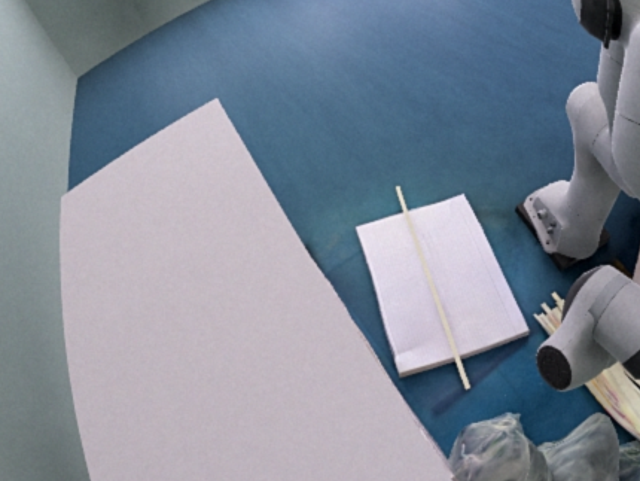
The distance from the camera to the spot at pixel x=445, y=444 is 0.715 metres.
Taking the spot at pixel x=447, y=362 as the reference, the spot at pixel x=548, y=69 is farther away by 0.397 metres.
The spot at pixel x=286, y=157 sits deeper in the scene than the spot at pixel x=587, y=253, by 0.462 metres.
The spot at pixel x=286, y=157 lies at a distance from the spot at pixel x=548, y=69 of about 1.004 metres.
